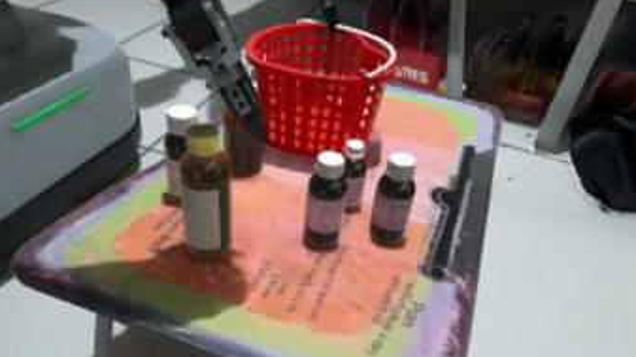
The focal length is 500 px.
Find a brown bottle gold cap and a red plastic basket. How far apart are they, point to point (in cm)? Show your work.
Brown bottle gold cap: at (199, 223), depth ≈ 48.6 cm
Red plastic basket: at (291, 127), depth ≈ 65.5 cm
Gap across the image ≈ 14.8 cm
Depth gap = 65.5 − 48.6 = 16.9 cm
Distance = √(gap across the image² + depth gap²) = √(14.8² + 16.9²) = 22.5 cm
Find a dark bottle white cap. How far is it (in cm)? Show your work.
Location: (385, 201)
Edges: (373, 204), (409, 213)
Size in pixels = √((409 − 373)² + (213 − 204)²) = 37 px
Real size ≈ 4.0 cm
Depth = focal length × real size ÷ size in pixels = 500 × 4.0 ÷ 37 = 54.1 cm
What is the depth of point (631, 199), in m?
1.18
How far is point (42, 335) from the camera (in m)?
0.73
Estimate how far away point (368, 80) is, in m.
0.60
